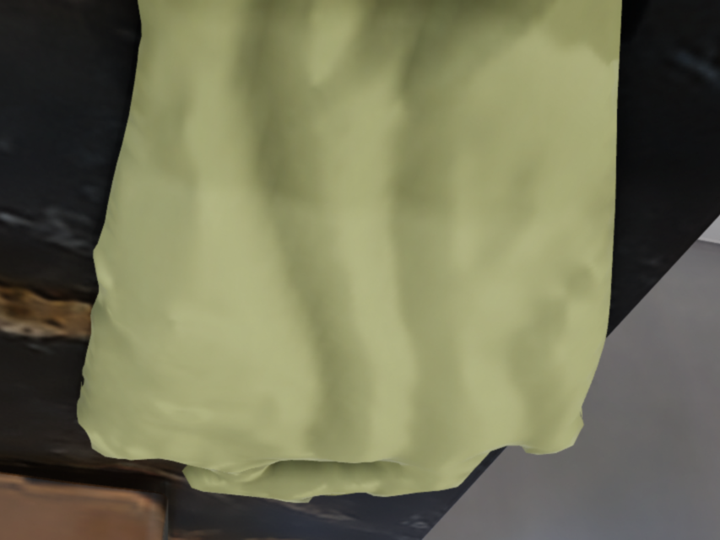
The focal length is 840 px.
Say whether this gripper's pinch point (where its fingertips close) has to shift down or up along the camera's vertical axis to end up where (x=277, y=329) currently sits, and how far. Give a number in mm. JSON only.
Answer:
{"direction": "down", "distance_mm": 23}

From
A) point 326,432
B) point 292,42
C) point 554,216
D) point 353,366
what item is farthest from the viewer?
point 326,432

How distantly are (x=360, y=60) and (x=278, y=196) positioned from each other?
0.031 metres

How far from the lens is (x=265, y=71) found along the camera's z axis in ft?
0.371

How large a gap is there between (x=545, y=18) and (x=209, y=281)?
0.072 m

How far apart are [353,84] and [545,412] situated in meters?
0.103

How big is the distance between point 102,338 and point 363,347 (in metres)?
0.053

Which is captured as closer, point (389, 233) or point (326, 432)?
point (389, 233)

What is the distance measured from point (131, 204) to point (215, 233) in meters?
0.015

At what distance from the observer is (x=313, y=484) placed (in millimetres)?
226

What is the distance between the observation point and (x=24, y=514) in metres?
0.229

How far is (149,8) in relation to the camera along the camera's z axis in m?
0.111

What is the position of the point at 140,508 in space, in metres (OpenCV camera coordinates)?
(-0.061, 0.067, 0.237)

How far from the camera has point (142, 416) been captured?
0.608 feet

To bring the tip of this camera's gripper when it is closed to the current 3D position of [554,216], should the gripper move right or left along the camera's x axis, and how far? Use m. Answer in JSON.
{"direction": "right", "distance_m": 0.032}

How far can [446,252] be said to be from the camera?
0.455ft

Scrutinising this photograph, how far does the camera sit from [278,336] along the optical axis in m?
0.161

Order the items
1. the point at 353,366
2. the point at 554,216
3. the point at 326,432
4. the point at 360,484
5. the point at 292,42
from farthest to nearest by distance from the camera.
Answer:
the point at 360,484 → the point at 326,432 → the point at 353,366 → the point at 554,216 → the point at 292,42

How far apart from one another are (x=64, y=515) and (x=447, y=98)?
175mm

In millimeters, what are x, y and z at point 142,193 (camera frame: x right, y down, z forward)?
(-35, -12, 135)

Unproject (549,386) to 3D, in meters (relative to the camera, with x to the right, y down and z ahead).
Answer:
(0.040, 0.025, 0.176)

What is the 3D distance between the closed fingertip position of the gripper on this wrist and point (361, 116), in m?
0.029

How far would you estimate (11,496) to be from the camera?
0.231 metres

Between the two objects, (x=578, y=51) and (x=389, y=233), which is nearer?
(x=578, y=51)

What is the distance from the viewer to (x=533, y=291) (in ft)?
0.494

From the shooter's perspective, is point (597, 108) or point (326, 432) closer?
point (597, 108)

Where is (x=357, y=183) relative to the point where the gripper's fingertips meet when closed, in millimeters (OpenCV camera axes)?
(1, -1, 38)
